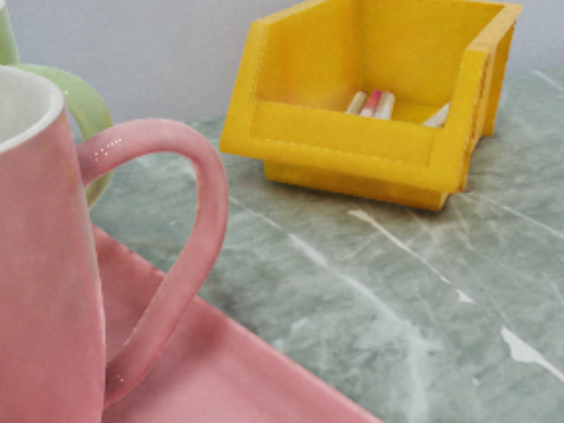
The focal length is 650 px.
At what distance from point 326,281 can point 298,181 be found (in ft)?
0.30

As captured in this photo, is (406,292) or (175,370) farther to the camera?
(406,292)

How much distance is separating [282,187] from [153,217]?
6.8 centimetres

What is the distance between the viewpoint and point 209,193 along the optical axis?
0.18m

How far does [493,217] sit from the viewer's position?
0.32 m

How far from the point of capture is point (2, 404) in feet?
0.47

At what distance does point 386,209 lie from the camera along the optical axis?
0.33m

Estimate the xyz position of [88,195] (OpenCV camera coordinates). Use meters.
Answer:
(-0.062, -0.005, 0.236)

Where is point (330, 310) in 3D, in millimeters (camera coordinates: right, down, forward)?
(21, 40, 257)

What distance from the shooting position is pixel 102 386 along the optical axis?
17.8cm

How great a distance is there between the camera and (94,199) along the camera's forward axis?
24.0 cm

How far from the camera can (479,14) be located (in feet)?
1.34

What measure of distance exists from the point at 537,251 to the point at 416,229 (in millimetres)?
59

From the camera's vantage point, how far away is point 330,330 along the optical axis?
24.5cm

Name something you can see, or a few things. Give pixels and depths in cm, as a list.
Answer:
- yellow bin (300,147): 31.9 cm

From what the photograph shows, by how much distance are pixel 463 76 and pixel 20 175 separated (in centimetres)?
21.7
